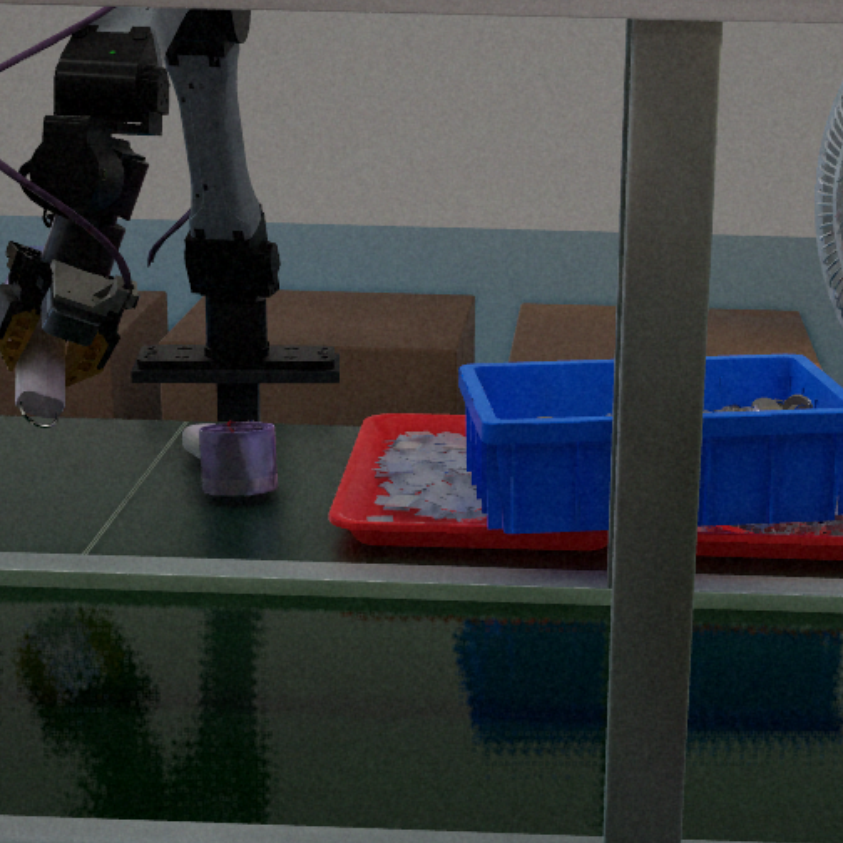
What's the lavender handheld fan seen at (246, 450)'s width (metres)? Around 0.06 m.
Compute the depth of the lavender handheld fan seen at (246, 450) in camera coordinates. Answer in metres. Around 1.67 m.
